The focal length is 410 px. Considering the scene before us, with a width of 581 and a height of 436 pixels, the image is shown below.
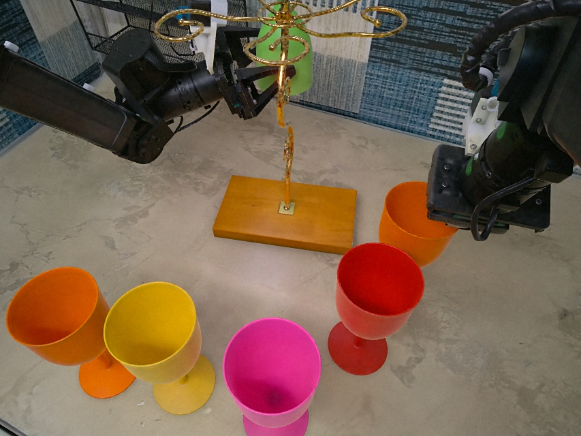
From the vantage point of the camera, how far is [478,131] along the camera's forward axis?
405 mm

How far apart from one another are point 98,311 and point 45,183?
0.44 metres

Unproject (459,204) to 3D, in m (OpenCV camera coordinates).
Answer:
(0.150, -0.012, 0.373)

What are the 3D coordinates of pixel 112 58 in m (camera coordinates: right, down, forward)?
(-0.218, -0.195, 0.496)

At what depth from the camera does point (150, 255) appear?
0.61 m

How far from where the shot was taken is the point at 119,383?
49.0cm

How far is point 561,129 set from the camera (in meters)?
0.20

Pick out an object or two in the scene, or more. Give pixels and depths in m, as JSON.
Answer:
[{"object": "black mesh shelf organizer", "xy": [129, 9], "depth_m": 0.798}, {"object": "pink wine glass", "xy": [284, 384], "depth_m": 0.427}, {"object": "wine glass rack", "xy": [245, 197], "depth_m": 0.663}, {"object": "red wine glass", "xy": [376, 283], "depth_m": 0.472}, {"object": "orange wine glass", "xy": [61, 303], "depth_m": 0.436}, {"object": "yellow wine glass", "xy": [157, 338], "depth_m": 0.443}]

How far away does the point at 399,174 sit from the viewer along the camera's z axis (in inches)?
28.87

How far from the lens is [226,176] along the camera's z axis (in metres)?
0.73

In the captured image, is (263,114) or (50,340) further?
(263,114)

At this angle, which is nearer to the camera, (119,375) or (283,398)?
(283,398)

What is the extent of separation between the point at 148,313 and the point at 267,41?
0.37m

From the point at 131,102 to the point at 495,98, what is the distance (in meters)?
0.44

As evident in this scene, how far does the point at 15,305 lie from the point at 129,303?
0.11 metres

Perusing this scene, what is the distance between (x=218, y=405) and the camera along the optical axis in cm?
48.0

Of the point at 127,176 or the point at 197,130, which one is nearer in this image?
the point at 127,176

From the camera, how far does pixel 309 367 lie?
0.39 metres
